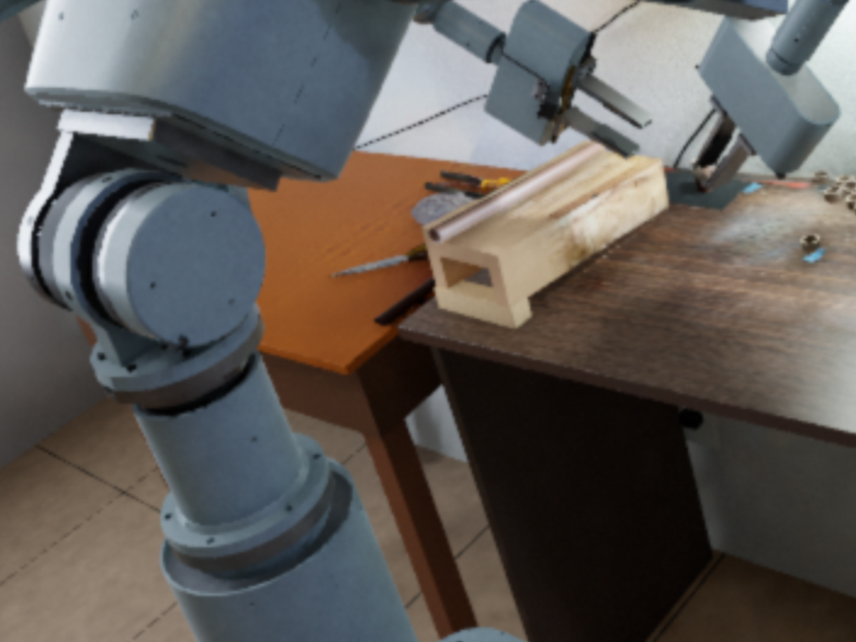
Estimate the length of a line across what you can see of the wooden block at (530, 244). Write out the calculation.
Actual size ≈ 33.1 cm
Edges: (435, 295), (663, 173)
Size in the image = √((663 - 435)² + (295 - 173)²) = 259 px
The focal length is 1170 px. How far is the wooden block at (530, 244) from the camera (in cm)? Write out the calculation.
Depth = focal length × actual size / size in the image = 1170 × 33.1 / 259 = 149.5 cm
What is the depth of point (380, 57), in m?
0.809
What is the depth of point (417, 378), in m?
1.524
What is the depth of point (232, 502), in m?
0.863
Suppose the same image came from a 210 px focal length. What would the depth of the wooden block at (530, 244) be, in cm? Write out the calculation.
Depth = focal length × actual size / size in the image = 210 × 33.1 / 259 = 26.8 cm
